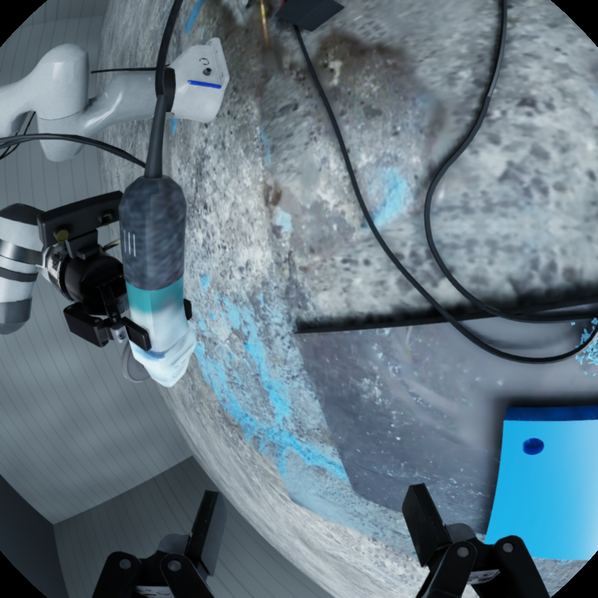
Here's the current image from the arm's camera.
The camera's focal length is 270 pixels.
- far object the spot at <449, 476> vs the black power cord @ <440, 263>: the spot at <449, 476>
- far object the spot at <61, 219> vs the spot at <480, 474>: the spot at <480, 474>
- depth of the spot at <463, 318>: 26.3 cm
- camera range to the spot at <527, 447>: 21.0 cm
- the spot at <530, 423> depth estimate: 19.6 cm
